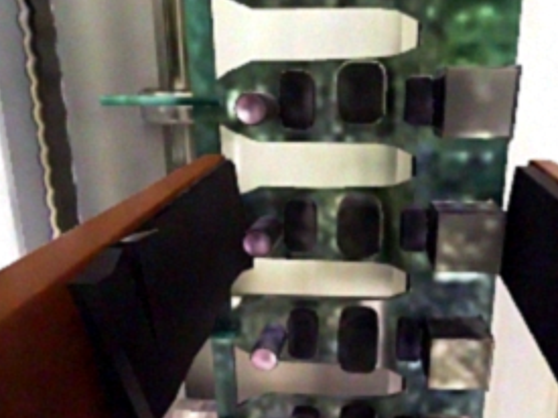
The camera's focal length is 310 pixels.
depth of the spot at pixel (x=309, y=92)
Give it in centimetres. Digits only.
6.3
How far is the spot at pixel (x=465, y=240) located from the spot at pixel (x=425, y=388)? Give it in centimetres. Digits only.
4.5
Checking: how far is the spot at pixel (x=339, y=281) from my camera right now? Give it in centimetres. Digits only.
25.6
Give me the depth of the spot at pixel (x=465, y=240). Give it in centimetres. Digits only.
5.7
